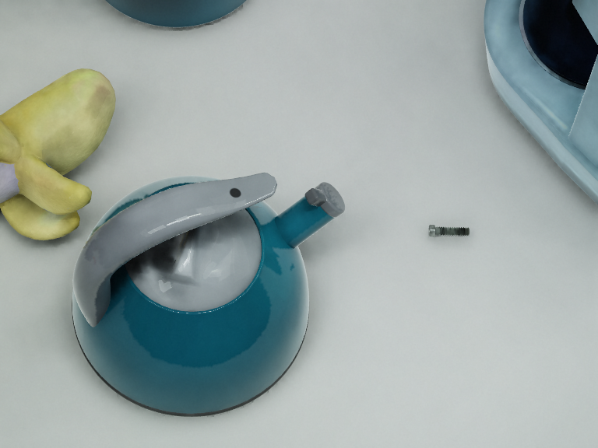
Q: Report the point-to-point distance between the spot at pixel (99, 335) and the teal kettle at (149, 359). Report lengths in mm. Digits only.
A: 31
Q: Let me know the depth of the yellow banana plush at (26, 132). Report lengths in mm. Digits only.
A: 1171
Q: Estimate the distance that separates the spot at pixel (100, 440) and the yellow banana plush at (26, 132). Report lengths in mm. Digits only.
A: 163
